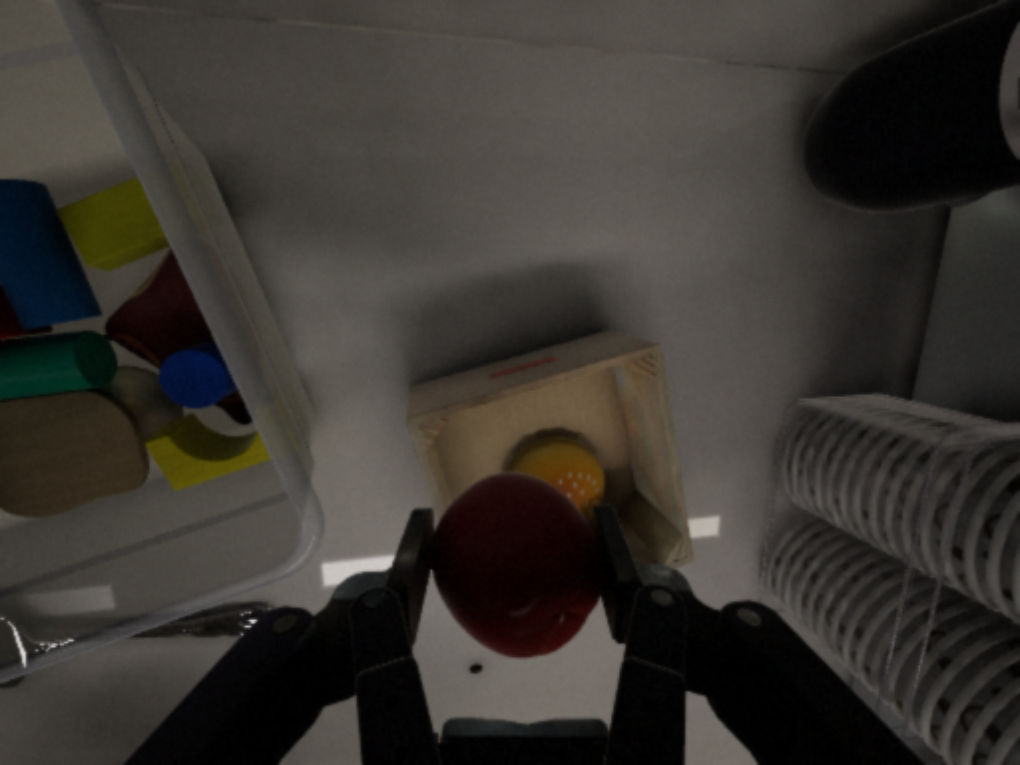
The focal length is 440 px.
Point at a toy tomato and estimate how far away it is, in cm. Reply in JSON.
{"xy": [546, 570], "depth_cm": 12.0}
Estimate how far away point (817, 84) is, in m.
0.277
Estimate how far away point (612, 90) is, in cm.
25.4
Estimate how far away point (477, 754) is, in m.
0.077
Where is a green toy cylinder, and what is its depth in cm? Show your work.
Position in the image: (78, 371)
Endpoints: (53, 334), (60, 392)
Apparent size = sqrt((60 - 53)^2 + (392 - 334)^2) = 58 px
Actual size ≈ 2.7 cm
Depth = focal length * actual size / apparent size = 440 * 2.7 / 58 = 20.5 cm
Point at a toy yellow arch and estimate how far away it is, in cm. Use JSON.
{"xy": [184, 463], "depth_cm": 22.0}
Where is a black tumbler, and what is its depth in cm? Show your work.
Position in the image: (923, 140)
Endpoints: (901, 43), (941, 202)
Apparent size = sqrt((941 - 901)^2 + (202 - 43)^2) = 164 px
Actual size ≈ 8.1 cm
Depth = focal length * actual size / apparent size = 440 * 8.1 / 164 = 21.7 cm
